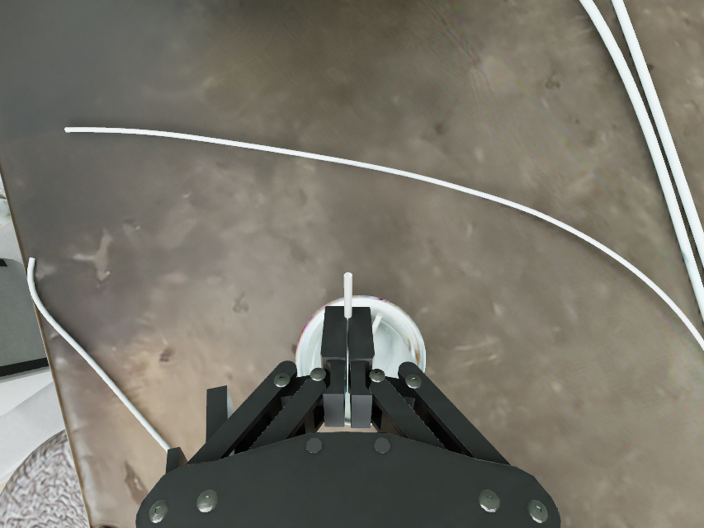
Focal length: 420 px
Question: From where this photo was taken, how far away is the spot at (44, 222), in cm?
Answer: 22.2

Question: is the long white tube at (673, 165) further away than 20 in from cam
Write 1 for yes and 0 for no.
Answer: 0

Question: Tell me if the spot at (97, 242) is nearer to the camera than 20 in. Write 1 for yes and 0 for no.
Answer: 1

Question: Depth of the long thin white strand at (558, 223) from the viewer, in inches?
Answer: 8.7

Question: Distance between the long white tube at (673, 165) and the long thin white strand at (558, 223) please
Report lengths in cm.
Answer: 7.2

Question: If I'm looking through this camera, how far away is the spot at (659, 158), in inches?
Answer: 8.8

